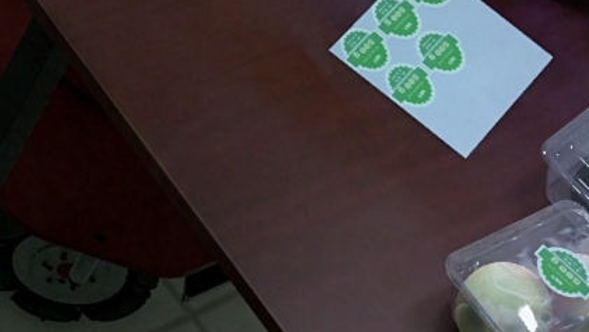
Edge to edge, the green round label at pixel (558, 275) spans 0.06 m.
